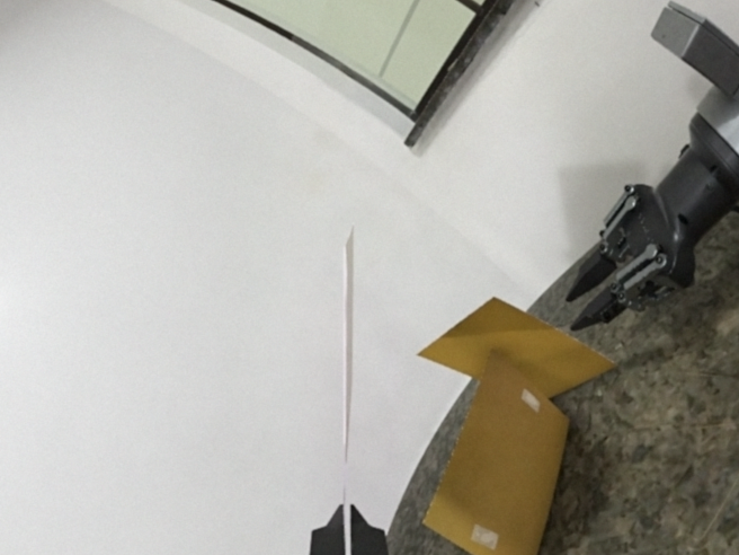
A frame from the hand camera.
<question>How far apart are pixel <730, 499> and the card at pixel <536, 341> in real space, point to point? (in centimetres)</question>
<answer>23.2 centimeters</answer>
<question>What's the camera depth reading for pixel <601, 482>? (in centimetres)</question>
<answer>28.8 centimeters</answer>
<question>From the camera, how far is the yellow rectangular sheet at pixel <527, 442>? (in centimetres)</question>
<answer>34.4 centimeters</answer>
<question>how far between the yellow rectangular sheet at pixel <527, 442> and pixel <601, 482>
(in centimetres)</question>
<answer>8.2 centimeters</answer>
<question>What is the distance between pixel <536, 415> and pixel <522, 484>, measured point to point? (in centimetres)</question>
<answer>7.7 centimeters</answer>
<question>How far away does the card at pixel <536, 341> sit from the point where this was shot? (in centimetres)</question>
<answer>37.0 centimeters</answer>
<question>Guess how far pixel <455, 452> is from the lens. (in centimetres)</question>
<answer>30.1 centimeters</answer>
<question>So is pixel <531, 422> further from the camera than 80 centimeters, would you say? (yes/no)</question>
<answer>no</answer>
